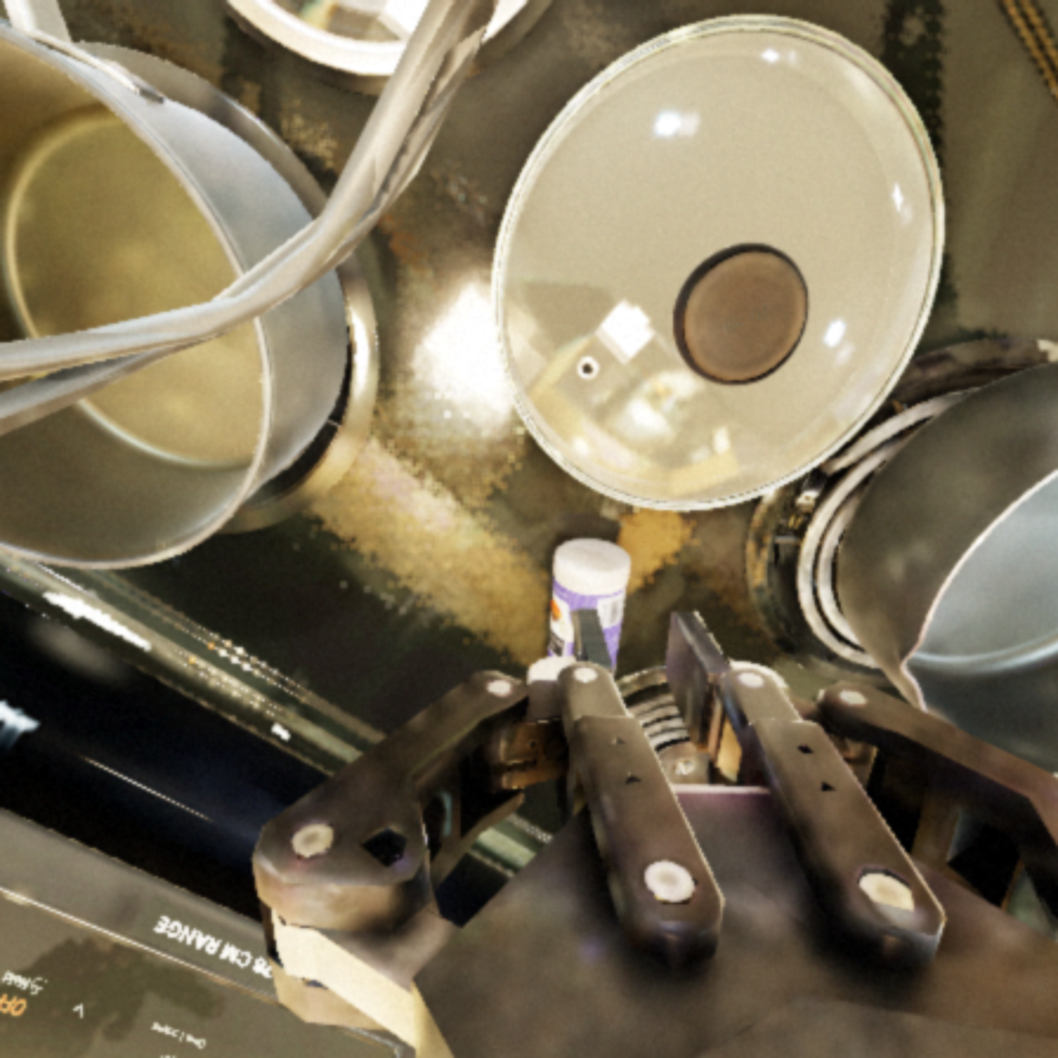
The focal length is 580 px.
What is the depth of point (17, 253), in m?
0.280
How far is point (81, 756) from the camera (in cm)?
33.5
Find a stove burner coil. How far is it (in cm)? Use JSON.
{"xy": [893, 423], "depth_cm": 31.8}
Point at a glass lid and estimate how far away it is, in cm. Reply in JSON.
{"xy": [655, 284], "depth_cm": 25.2}
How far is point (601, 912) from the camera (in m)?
0.072
